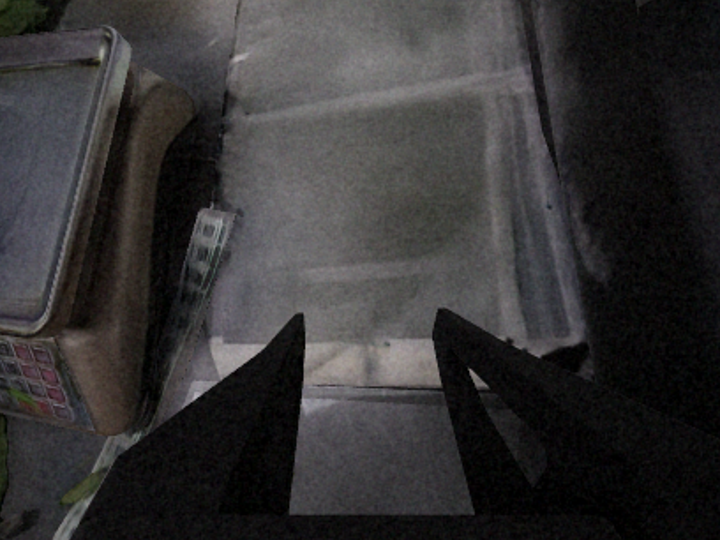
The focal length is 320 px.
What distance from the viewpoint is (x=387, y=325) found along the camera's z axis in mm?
272

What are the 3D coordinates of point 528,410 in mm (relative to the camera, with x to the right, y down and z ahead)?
(34, 28, 69)

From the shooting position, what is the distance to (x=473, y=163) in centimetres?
28.8

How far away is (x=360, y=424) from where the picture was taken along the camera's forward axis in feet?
0.865

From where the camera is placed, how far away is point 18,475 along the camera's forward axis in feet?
0.984

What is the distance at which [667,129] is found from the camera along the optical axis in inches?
10.61

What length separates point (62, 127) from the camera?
9.42 inches

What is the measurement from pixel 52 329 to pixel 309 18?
372 mm

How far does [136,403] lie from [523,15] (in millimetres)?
502

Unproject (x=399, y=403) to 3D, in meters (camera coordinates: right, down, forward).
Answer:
(0.030, 0.107, 0.263)

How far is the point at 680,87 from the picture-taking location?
0.878 feet

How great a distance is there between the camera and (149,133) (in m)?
0.283

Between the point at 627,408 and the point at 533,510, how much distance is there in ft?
0.092

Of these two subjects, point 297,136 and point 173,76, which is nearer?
point 297,136

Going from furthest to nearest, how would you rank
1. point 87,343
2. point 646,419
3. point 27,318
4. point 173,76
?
1. point 173,76
2. point 87,343
3. point 27,318
4. point 646,419

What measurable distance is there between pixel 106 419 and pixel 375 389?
0.233m

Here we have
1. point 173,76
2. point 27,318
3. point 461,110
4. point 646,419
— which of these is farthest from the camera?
point 173,76

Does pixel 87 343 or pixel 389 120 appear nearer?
pixel 87 343

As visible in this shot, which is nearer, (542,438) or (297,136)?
(542,438)

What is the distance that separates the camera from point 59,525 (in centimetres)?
28.5

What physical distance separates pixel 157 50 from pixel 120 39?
0.172 m

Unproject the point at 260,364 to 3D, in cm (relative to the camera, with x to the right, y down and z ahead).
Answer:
(-2.4, 2.3, 7.6)

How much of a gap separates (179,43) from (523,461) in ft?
1.801
